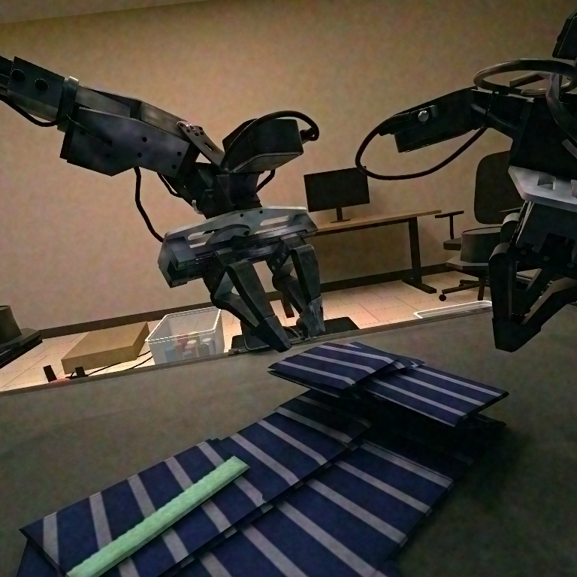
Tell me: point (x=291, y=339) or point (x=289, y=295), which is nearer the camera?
point (x=289, y=295)
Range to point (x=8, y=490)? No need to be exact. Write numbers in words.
thirty-one centimetres
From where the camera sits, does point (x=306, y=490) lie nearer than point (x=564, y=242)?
no
